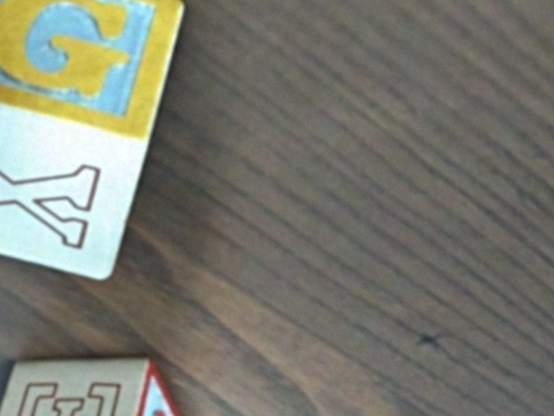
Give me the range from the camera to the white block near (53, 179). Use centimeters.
14.3
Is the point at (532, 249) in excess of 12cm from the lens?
yes
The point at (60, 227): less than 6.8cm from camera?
no
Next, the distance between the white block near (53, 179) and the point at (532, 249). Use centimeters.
8.6
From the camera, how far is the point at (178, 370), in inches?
8.9
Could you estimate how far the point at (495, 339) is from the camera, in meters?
0.208
